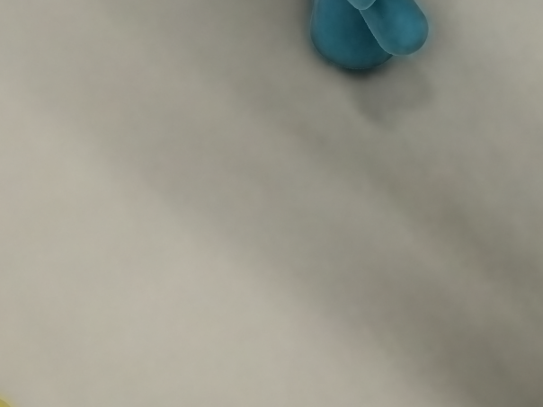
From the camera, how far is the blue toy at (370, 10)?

88.0 cm

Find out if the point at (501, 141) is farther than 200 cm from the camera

no

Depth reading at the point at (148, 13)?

92.2 cm

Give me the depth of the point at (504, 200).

89.5 cm

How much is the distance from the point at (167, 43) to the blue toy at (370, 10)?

6.9 cm

